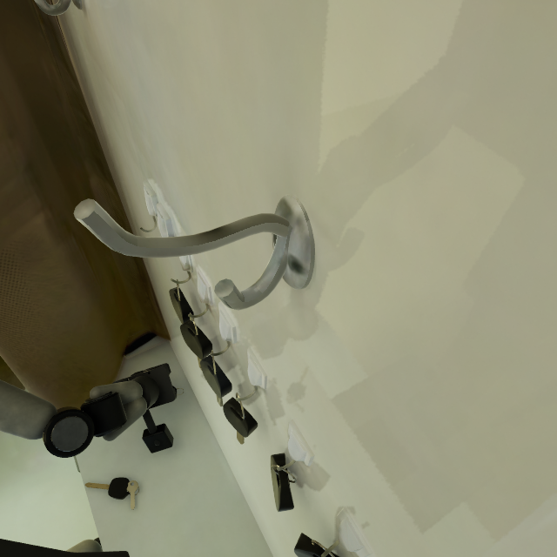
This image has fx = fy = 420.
**Question:** So how far away from us is the silver coat hook @ (290, 250) in this picture?
**Answer:** 6 inches.

**Question:** How far from the camera would you say the wide black key @ (281, 494) is?
**Answer:** 11 inches.

**Question:** How much is the distance from the silver coat hook @ (290, 250) to the wide black key @ (281, 494)?
**Answer:** 8 inches.

**Question:** Give me the range from the camera to pixel (38, 551).
**Answer:** 7 inches.

**Question:** Checking: how far is pixel (357, 529) from pixel (38, 551)?
**Answer:** 6 inches.

**Question:** Which one is more in the foreground, pixel (56, 418) or pixel (325, 553)?
**Answer:** Pixel (325, 553).

**Question:** What's the distance from my viewpoint to pixel (217, 291)?
**Answer:** 6 inches.

**Question:** Tell me how far it is between pixel (56, 418) and pixel (325, 553).
**Answer:** 19 inches.

